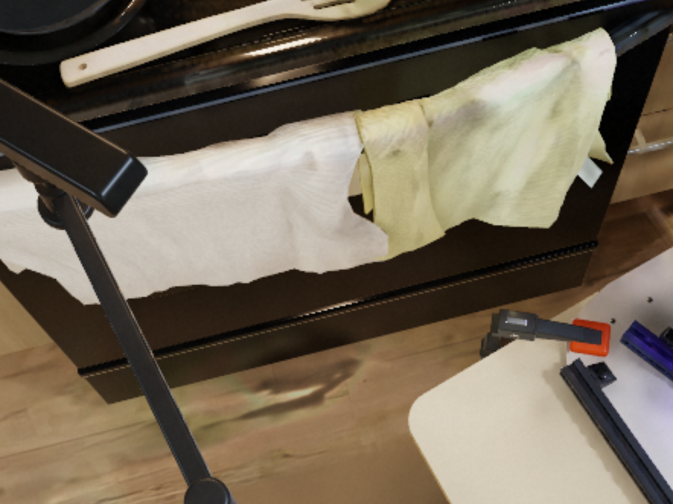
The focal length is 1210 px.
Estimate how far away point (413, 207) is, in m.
1.244
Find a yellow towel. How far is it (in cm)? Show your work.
Position in the image: (491, 160)
Endpoints: (362, 190), (599, 120)
Size in the image = sqrt((599 - 362)**2 + (190 - 120)**2) = 247 px
Real size ~ 25.5 cm
Depth = focal length * real size / size in the image = 1210 * 25.5 / 247 = 124.9 cm
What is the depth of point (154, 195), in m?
1.126
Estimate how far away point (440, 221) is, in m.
1.339
